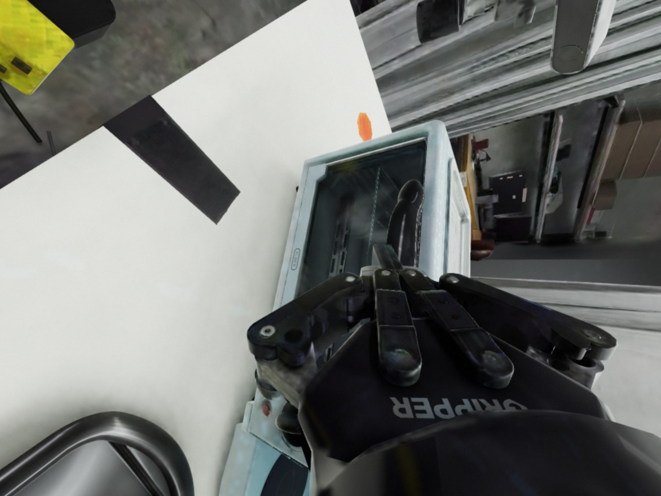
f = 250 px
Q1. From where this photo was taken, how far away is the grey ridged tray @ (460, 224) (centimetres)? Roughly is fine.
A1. 35 cm

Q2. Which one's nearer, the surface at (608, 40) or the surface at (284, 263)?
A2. the surface at (284, 263)

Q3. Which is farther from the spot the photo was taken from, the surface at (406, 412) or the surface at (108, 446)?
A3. the surface at (108, 446)

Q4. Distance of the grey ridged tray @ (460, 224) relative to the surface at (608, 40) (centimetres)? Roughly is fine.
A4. 166 cm

